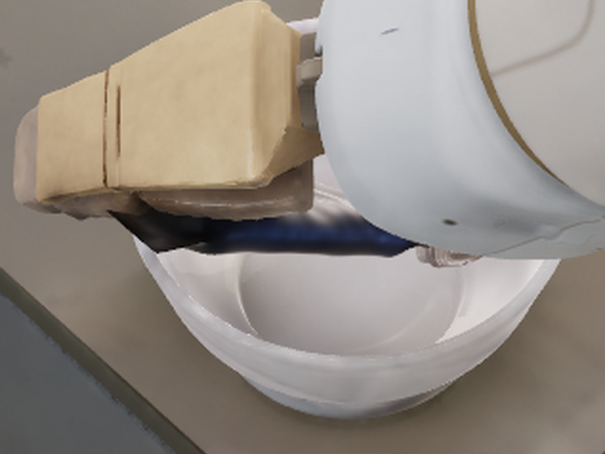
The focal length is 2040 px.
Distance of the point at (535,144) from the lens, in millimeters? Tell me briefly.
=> Roughly 426 millimeters from the viewpoint.
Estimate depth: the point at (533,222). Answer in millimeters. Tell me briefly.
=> The point at (533,222) sits about 457 millimeters away.
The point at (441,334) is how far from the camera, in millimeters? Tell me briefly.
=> About 625 millimeters from the camera.
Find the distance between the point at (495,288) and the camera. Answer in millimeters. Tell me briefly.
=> The depth is 618 millimeters.
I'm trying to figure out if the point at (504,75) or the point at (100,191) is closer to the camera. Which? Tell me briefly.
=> The closer one is the point at (504,75).
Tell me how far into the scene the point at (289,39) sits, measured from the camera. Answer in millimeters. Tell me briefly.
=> 478 millimeters or so.
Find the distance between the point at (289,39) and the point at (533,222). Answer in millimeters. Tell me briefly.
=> Estimated: 72 millimeters.
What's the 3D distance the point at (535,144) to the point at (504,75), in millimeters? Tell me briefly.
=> I get 16 millimeters.
